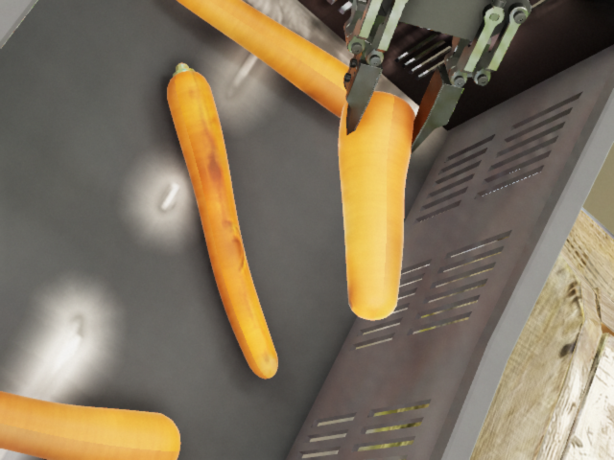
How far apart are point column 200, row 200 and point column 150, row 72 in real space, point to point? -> Approximately 110 mm.
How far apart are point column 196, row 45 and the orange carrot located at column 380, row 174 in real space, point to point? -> Approximately 278 mm.
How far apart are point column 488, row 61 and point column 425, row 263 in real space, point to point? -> Approximately 254 mm.
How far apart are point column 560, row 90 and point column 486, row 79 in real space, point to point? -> Approximately 230 mm.
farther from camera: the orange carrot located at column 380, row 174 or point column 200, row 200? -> Point column 200, row 200.
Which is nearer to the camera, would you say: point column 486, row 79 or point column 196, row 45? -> Point column 486, row 79.
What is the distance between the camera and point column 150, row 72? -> Approximately 815 mm.
